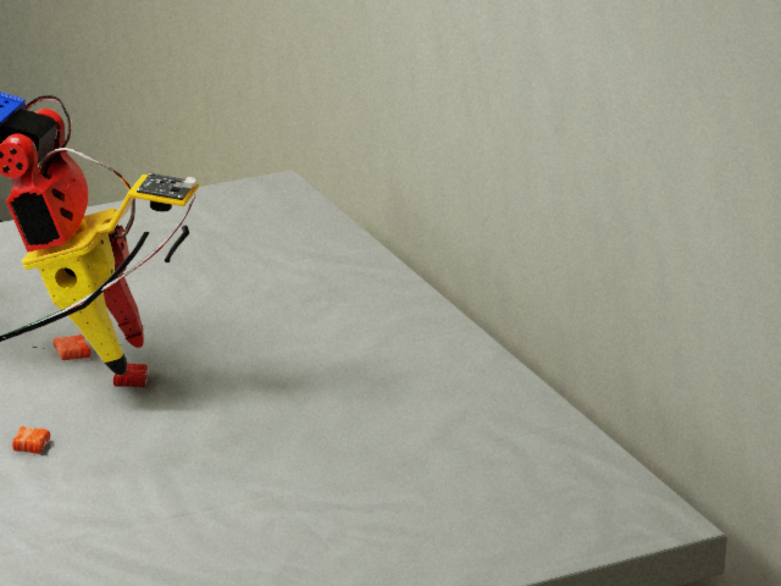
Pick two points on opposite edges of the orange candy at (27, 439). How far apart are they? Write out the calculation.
Physical size ≈ 2.2 cm
Opposite edges: (13, 438), (47, 442)
Size in the image = √((47 - 13)² + (442 - 438)²) = 34 px
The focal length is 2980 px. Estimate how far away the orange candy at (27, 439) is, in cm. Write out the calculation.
Distance = focal length · physical size / size in the image = 2980 · 2.2 / 34 = 192.8 cm
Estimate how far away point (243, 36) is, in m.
2.573
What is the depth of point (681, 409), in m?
2.018
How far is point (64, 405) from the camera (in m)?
1.979
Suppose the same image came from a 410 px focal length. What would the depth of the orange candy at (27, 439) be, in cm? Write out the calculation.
Distance = focal length · physical size / size in the image = 410 · 2.2 / 34 = 26.5 cm
